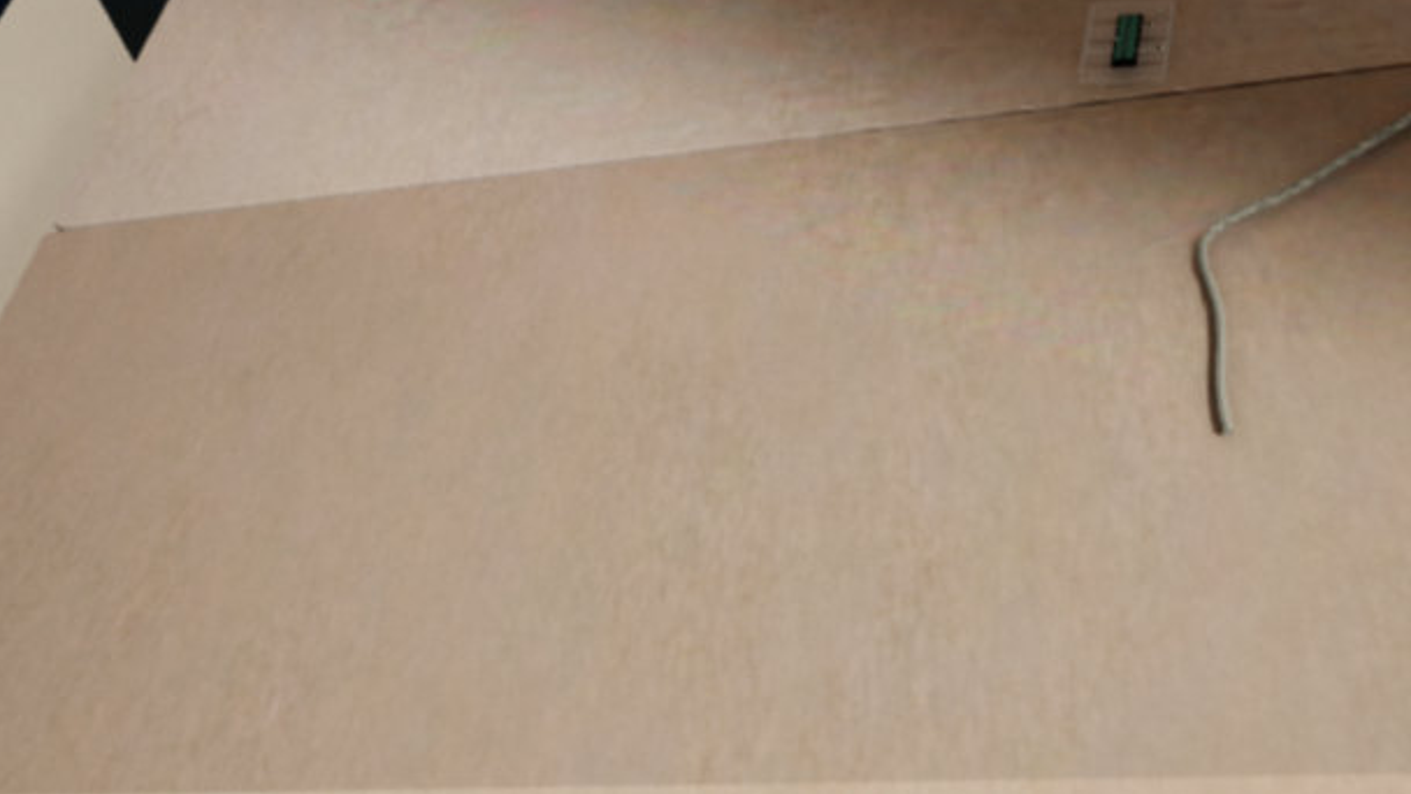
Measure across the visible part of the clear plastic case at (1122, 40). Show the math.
True size ≈ 4.6 cm
Edge pixels: (1084, 40), (1171, 40)
Size in pixels = 1171 - 1084 = 87 px
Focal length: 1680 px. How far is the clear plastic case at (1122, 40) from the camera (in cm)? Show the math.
Distance from the camera = focal length × true size / size in pixels = 1680 × 4.6 / 87 = 88.8 cm
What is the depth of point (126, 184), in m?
1.00
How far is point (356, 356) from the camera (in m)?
0.84
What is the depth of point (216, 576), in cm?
76.2
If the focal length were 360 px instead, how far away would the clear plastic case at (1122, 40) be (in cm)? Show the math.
Distance from the camera = focal length × true size / size in pixels = 360 × 4.6 / 87 = 19.0 cm
